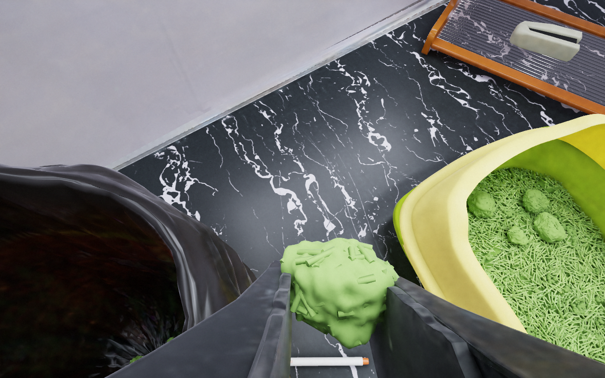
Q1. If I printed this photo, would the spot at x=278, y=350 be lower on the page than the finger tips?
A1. yes

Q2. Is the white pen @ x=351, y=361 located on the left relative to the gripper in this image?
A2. no

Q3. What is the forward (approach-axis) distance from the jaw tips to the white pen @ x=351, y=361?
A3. 114 mm

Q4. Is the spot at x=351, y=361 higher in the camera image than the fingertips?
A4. no

